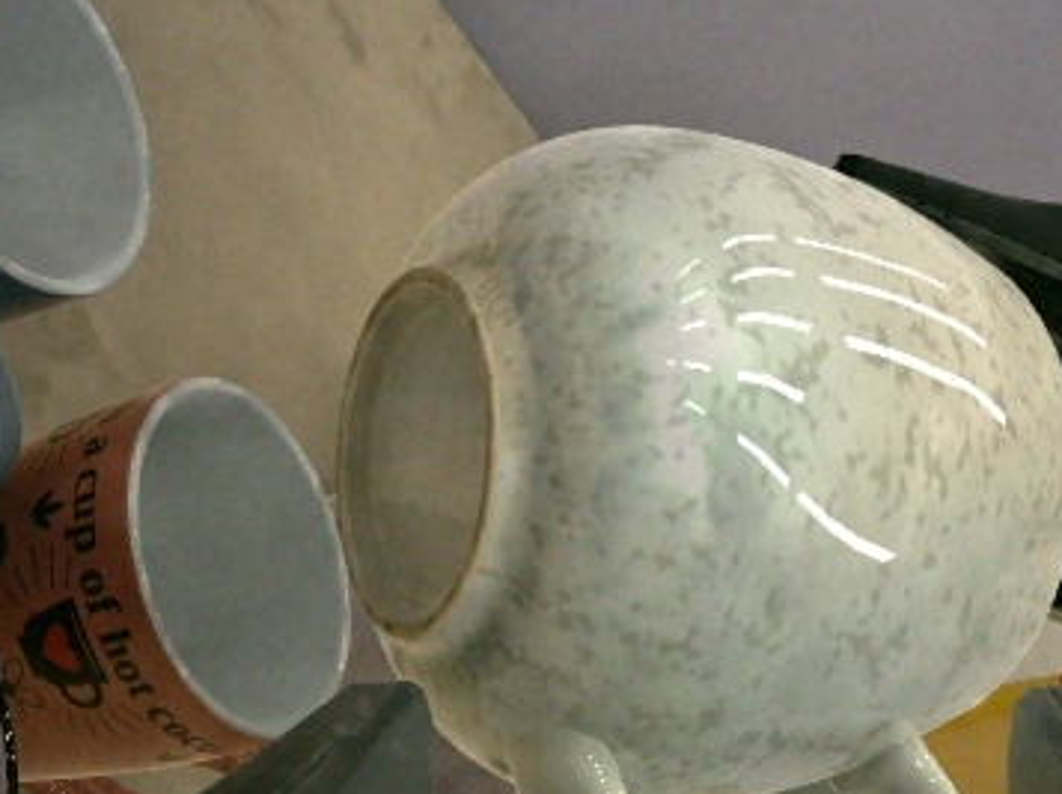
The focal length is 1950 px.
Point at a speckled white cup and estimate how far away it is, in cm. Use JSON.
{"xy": [709, 483], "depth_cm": 23.9}
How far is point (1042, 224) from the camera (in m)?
0.30
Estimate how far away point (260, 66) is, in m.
0.60
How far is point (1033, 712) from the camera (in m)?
0.14
